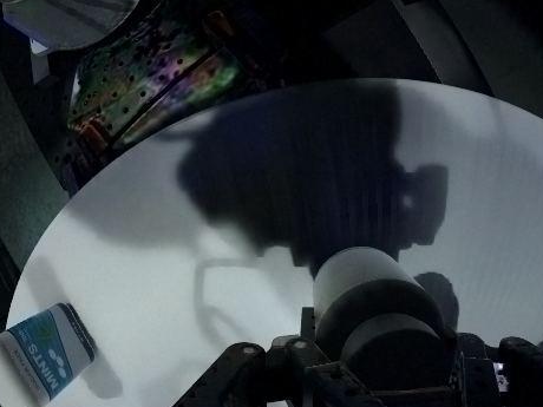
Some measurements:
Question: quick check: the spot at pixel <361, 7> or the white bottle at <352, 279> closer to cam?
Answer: The white bottle at <352, 279>.

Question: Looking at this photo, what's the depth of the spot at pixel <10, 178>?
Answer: Approx. 14 inches.

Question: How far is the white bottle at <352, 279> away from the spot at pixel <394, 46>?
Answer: Approx. 53 inches.

